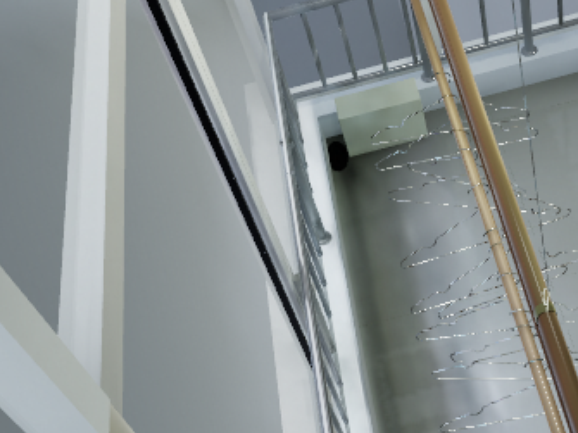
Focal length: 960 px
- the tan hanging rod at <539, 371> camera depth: 168 cm
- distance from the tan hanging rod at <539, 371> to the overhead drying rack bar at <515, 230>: 30 cm
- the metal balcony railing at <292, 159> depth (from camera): 298 cm
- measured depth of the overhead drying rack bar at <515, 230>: 155 cm
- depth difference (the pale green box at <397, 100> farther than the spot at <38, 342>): 269 cm
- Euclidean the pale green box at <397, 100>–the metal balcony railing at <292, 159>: 79 cm
